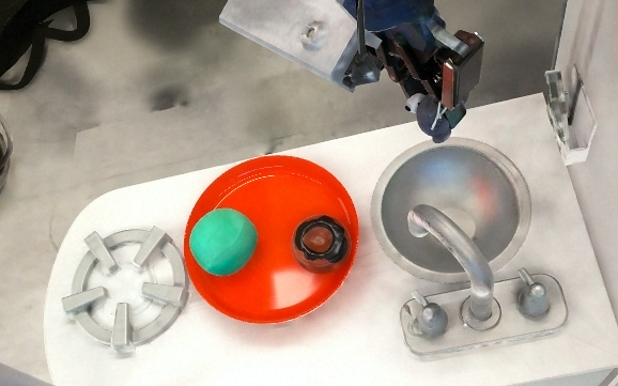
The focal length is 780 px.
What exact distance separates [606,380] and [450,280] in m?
0.225

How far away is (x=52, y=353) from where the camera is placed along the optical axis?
2.725ft

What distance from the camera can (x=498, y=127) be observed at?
846 millimetres

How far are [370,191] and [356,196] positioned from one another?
1.6 centimetres

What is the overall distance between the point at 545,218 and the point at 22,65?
1.171 m

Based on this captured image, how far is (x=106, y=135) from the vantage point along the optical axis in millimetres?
1478

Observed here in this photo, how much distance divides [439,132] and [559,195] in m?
0.227

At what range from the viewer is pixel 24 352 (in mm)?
1324

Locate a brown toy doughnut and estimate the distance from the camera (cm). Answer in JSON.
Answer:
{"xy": [321, 237], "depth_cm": 77.5}

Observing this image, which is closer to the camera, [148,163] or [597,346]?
[597,346]

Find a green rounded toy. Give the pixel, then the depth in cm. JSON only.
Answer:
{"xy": [217, 240], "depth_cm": 75.8}

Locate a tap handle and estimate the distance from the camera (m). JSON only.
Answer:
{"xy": [535, 293], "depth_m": 0.708}

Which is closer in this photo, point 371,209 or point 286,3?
point 286,3

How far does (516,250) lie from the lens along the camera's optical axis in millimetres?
784

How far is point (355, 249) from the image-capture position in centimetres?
76.8

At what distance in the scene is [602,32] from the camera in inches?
24.23

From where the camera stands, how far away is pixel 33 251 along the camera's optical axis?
140.2 cm

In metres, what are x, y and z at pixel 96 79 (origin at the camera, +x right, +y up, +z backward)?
(-0.416, 0.221, -1.536)

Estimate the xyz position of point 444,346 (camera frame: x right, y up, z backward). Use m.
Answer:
(0.129, -0.148, -0.744)

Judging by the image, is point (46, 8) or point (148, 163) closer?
point (148, 163)
